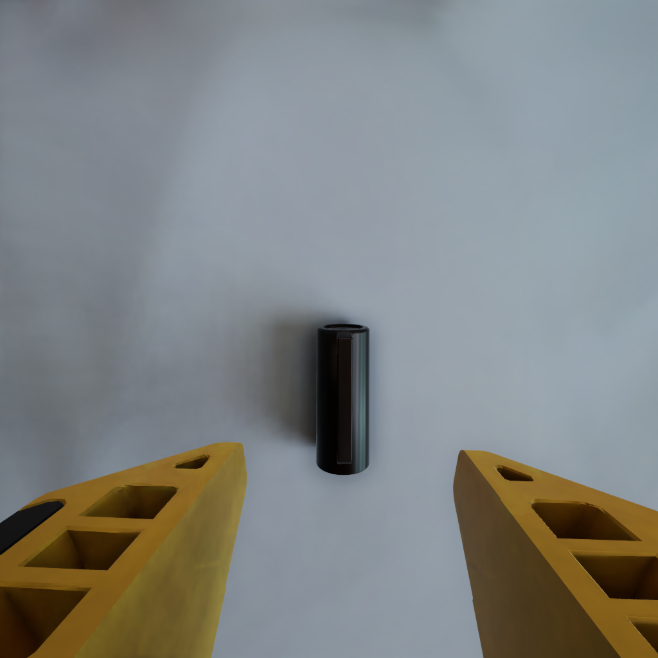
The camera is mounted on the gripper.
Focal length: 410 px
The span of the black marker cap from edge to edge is 1.6 cm.
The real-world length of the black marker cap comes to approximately 4.6 cm.
